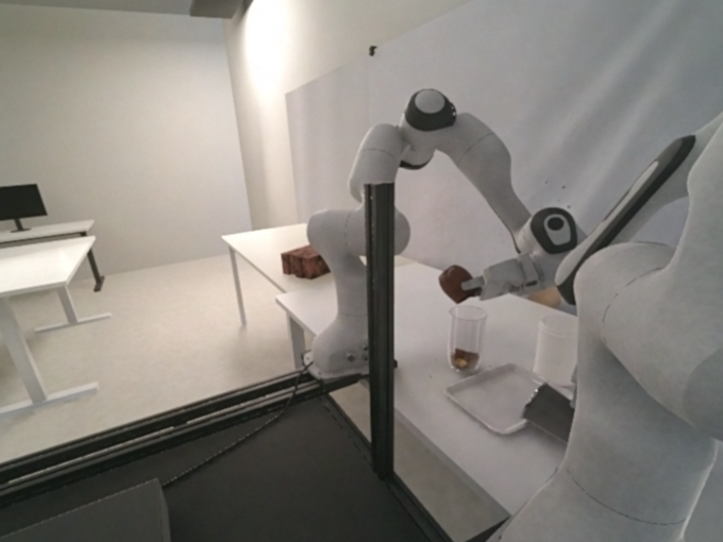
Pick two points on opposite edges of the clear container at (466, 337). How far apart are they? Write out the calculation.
True size ≈ 16.8 cm
Edge pixels: (465, 373), (468, 306)
Apparent size = sqrt((468 - 465)^2 + (373 - 306)^2) = 67 px
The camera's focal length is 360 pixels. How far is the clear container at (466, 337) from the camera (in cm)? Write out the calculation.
Distance = focal length * true size / apparent size = 360 * 16.8 / 67 = 90.3 cm
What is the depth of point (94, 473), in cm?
72.3
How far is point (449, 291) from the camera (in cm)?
86.8
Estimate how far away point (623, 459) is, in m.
0.348
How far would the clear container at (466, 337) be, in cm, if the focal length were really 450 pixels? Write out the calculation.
Distance = focal length * true size / apparent size = 450 * 16.8 / 67 = 112.8 cm
